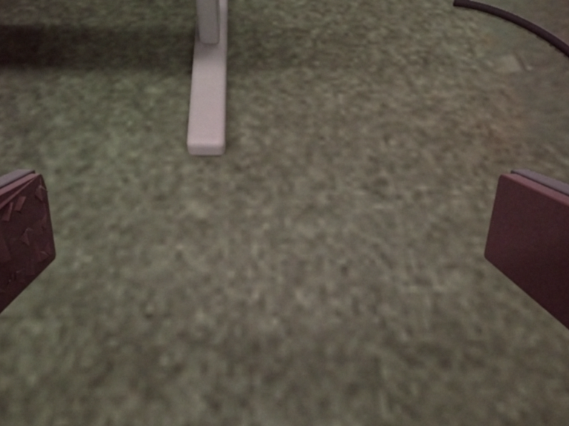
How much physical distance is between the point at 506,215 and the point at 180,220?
1.547ft

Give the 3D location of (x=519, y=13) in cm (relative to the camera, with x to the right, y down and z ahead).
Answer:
(41.4, -35.3, 79.0)

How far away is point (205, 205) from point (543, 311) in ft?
1.356

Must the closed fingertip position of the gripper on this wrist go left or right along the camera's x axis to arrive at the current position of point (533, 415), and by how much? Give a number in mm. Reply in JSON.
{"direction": "right", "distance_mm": 253}

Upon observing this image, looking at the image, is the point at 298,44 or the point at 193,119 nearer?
the point at 193,119

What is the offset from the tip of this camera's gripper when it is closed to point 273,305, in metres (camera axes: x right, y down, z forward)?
(-0.011, 0.103, 0.392)

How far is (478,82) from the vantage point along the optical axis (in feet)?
2.275

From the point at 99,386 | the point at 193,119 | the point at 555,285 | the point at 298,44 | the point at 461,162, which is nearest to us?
the point at 555,285

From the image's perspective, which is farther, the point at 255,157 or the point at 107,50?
the point at 107,50

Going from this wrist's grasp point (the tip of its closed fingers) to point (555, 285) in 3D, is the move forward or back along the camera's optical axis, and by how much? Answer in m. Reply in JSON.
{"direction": "back", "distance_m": 0.017}

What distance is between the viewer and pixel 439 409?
44.6cm

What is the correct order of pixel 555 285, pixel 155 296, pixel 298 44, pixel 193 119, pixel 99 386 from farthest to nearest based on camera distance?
1. pixel 298 44
2. pixel 193 119
3. pixel 155 296
4. pixel 99 386
5. pixel 555 285

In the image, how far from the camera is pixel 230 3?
0.751m

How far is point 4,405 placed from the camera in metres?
0.409

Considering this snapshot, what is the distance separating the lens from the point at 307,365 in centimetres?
45.5

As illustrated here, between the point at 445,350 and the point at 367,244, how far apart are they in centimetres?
14.3

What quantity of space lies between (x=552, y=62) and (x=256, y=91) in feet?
1.595

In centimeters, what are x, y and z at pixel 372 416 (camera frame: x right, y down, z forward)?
(8.7, 20.3, 43.7)

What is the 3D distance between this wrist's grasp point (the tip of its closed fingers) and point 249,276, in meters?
0.415

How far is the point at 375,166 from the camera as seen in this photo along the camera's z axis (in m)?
0.594

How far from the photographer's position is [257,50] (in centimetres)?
69.4

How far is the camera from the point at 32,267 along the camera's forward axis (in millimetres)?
80

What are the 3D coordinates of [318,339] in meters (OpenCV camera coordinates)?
(0.037, 0.137, 0.470)

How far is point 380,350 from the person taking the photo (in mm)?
470

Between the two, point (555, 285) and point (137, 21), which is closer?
point (555, 285)

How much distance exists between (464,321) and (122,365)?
37.6 cm

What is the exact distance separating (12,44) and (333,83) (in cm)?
51.7
